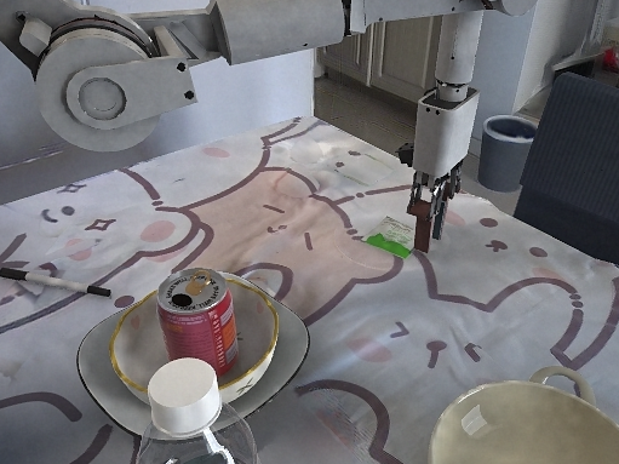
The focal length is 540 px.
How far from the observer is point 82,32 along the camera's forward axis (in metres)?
0.320

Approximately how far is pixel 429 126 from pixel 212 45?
249 mm

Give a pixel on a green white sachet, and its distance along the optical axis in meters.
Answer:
(383, 238), 0.720 meters

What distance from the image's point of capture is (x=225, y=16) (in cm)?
41.1

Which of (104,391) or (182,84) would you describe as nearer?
(182,84)

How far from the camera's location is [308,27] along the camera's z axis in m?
0.430

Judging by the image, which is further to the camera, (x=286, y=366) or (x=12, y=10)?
(x=286, y=366)

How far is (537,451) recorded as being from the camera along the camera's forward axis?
17.84 inches

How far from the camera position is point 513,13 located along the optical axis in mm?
462

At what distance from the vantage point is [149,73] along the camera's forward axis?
0.320m

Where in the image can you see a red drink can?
(200,292)

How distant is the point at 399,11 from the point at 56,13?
0.263 metres

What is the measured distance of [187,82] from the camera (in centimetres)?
32.9

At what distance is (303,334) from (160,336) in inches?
5.63

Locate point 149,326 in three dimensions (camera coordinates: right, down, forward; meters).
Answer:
(-0.157, 0.094, 0.560)

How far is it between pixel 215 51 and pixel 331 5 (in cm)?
9.9

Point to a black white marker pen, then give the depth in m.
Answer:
(62, 284), 0.650 m

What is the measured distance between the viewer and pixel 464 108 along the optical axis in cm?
57.6

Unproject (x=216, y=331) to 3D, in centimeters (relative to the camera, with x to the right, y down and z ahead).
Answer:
(-8.0, 8.6, 48.4)

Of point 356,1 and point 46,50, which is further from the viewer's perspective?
point 356,1
